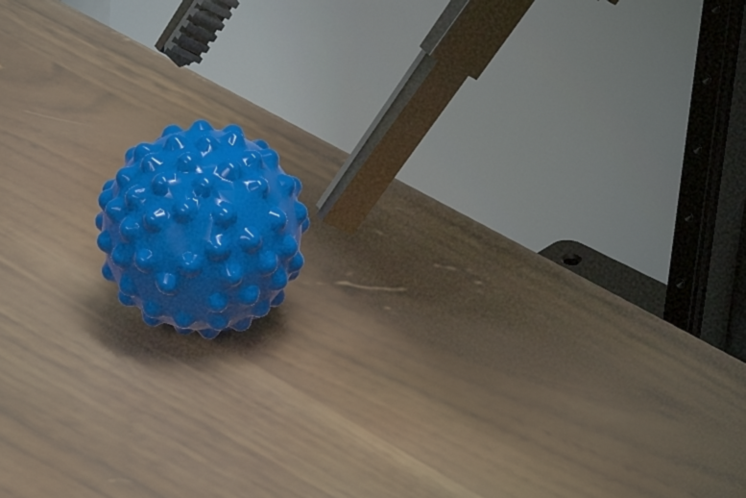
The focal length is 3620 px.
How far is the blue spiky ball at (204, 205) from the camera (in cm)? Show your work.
Physical size: about 6.0 cm
Edges: (185, 334), (216, 129)
Apparent size = sqrt((216 - 185)^2 + (334 - 129)^2) = 207 px
Distance = focal length * physical size / apparent size = 3620 * 6.0 / 207 = 104.9 cm
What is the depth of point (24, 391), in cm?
102.8
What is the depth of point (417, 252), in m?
1.10
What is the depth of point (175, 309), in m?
1.03
